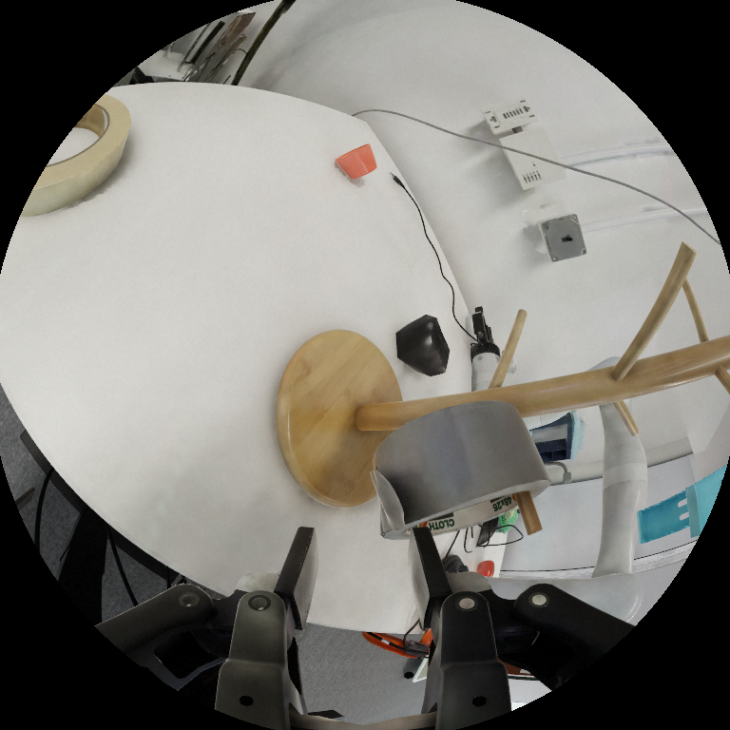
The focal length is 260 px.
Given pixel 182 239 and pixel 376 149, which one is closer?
pixel 182 239

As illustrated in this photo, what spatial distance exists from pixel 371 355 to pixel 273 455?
0.447ft

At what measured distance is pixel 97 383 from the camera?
0.085 m

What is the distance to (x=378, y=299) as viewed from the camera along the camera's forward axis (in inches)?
12.51

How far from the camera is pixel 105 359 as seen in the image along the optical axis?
3.57 inches

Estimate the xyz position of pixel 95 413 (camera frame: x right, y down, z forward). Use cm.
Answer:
(-14.2, 2.5, 8.2)

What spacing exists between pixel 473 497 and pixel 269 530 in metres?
0.142

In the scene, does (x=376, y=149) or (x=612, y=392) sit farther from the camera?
(x=376, y=149)

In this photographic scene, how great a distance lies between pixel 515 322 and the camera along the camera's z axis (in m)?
0.185

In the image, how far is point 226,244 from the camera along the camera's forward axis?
0.163 metres

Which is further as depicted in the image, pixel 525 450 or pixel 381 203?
pixel 381 203

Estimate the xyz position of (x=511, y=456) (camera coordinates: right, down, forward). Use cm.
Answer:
(6.6, 4.1, 9.9)

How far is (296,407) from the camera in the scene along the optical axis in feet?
0.578

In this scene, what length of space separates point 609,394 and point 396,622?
363 millimetres

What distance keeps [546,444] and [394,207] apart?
3.410 feet

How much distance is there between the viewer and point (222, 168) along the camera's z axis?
160 mm

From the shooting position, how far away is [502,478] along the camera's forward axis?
0.301 feet
